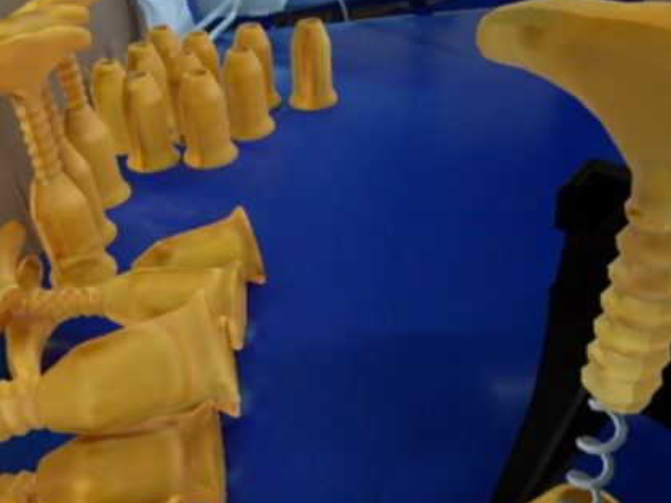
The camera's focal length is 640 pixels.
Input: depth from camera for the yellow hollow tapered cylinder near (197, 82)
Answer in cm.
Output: About 36.2 cm.
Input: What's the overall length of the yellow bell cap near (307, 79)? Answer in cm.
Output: It's about 6.0 cm long.
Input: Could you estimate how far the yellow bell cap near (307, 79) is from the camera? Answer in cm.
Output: Roughly 43.1 cm.
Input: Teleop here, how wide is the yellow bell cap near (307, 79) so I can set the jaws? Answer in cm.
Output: 2.7 cm wide.
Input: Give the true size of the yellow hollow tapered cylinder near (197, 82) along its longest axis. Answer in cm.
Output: I'd guess 5.7 cm.
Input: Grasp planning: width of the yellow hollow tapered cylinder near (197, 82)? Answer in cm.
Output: It measures about 2.6 cm.
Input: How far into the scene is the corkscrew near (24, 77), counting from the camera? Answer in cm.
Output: 24.6 cm or so.
